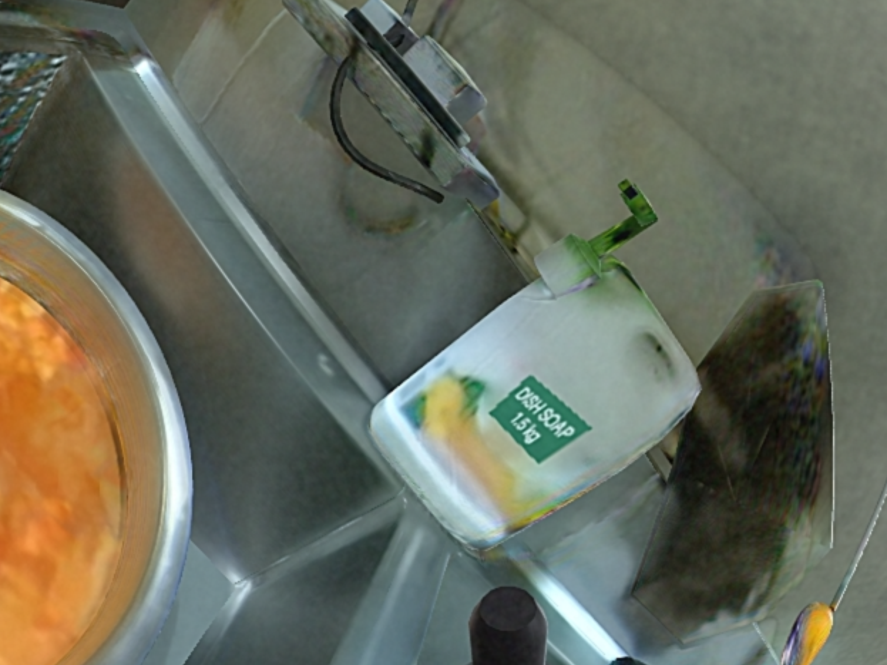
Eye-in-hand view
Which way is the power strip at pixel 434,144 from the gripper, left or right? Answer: left
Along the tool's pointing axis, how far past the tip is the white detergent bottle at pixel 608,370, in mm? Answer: 154mm
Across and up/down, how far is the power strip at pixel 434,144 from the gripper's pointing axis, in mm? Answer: left 57mm, up 296mm
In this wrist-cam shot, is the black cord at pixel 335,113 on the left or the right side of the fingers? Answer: left
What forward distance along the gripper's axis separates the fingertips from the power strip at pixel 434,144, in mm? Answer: 115mm
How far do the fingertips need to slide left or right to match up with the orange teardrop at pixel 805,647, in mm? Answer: right 233mm
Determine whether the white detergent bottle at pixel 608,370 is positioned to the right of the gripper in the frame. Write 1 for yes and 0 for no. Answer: 1
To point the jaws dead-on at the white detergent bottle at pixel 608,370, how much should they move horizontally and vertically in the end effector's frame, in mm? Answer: right 63mm, up 141mm
